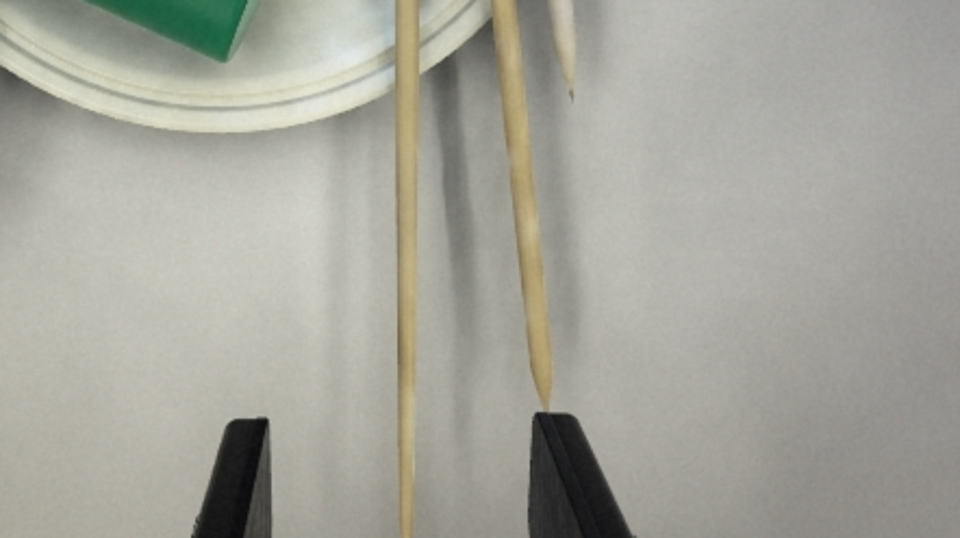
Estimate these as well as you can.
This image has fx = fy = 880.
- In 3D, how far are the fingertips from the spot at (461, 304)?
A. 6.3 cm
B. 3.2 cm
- A.
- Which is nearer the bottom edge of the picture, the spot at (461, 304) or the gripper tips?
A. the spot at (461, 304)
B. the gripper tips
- B.
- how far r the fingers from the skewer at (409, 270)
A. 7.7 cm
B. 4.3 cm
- B.
